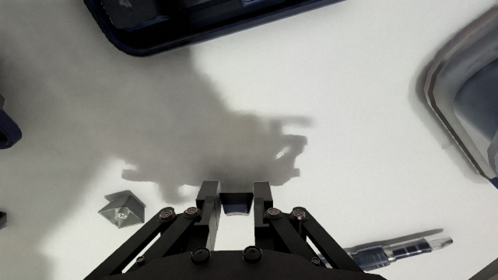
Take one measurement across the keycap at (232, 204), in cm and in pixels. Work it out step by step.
True size ~ 1.5 cm
Edge pixels: (221, 204), (251, 204)
Size in the image = 251 - 221 = 30 px
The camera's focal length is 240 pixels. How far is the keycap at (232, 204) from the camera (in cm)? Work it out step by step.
Distance = focal length * true size / size in the image = 240 * 1.5 / 30 = 12.0 cm
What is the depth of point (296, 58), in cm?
9.0
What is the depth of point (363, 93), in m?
0.099
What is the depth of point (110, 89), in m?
0.097
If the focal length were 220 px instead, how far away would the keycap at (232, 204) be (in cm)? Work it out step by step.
Distance = focal length * true size / size in the image = 220 * 1.5 / 30 = 11.0 cm
